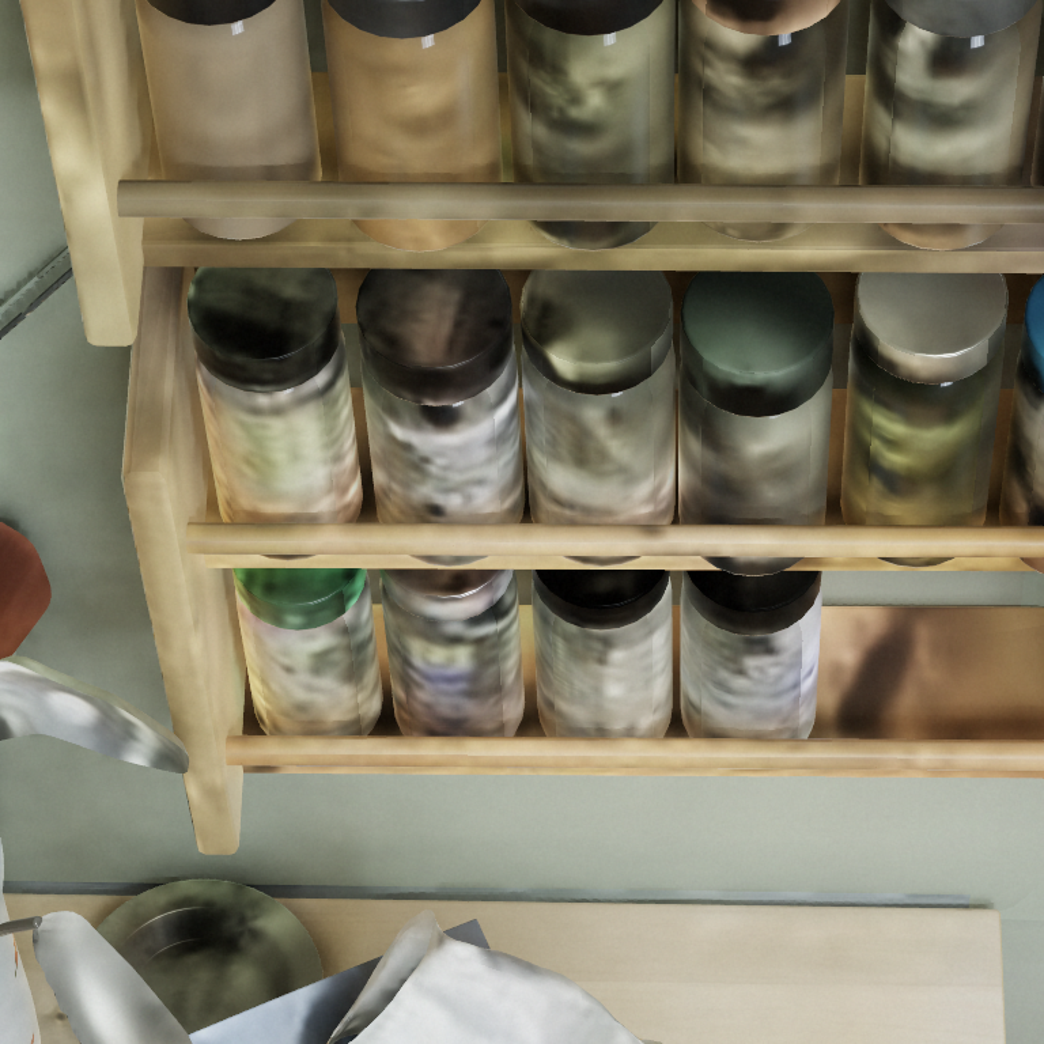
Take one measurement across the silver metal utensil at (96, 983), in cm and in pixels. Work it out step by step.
True size ≈ 2.6 cm
Edges: (62, 1012), (124, 960)
Apparent size = sqrt((124 - 62)^2 + (1012 - 960)^2) = 81 px
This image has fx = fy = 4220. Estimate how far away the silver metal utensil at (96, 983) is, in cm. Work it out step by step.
Depth = focal length * true size / apparent size = 4220 * 2.6 / 81 = 135.5 cm
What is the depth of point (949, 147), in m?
1.11
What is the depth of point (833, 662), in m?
1.41
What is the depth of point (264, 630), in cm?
133.2
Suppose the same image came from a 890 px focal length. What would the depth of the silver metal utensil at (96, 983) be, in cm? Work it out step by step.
Depth = focal length * true size / apparent size = 890 * 2.6 / 81 = 28.6 cm
